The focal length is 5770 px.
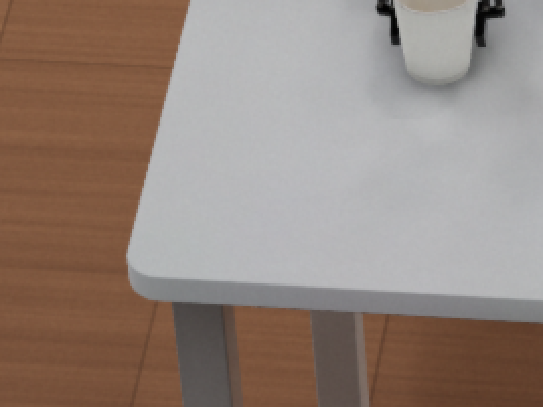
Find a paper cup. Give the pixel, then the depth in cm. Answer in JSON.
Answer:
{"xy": [434, 55], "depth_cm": 451.5}

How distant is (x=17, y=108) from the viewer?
223.48 inches

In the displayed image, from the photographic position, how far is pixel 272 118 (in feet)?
14.847

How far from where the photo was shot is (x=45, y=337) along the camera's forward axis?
5434 mm

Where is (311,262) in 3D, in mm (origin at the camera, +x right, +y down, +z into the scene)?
(30, 45, 4401)

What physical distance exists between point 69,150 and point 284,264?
4.084ft

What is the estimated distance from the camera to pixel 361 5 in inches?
181.83

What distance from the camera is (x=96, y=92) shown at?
568.6 cm

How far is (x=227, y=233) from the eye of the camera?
174.44 inches

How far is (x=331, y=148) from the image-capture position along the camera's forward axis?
449.4 centimetres

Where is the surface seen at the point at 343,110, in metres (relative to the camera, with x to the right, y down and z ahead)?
(0.056, -0.073, 4.527)

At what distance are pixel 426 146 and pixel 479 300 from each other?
17.6 centimetres

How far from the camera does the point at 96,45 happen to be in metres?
5.738
